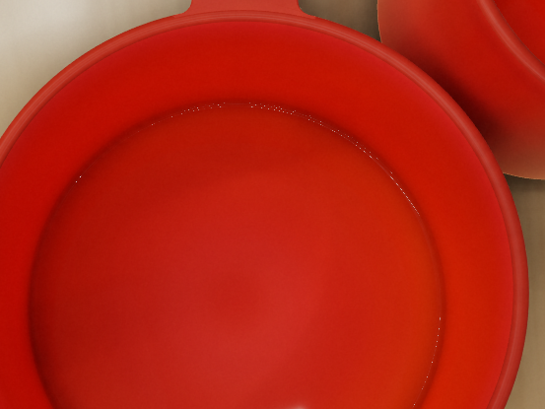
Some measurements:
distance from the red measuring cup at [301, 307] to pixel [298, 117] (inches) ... 1.2
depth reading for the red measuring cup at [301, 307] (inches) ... 6.2
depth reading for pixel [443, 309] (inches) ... 6.2
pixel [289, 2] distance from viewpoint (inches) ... 5.1
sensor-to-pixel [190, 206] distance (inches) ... 6.2
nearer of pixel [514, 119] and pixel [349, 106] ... pixel [514, 119]
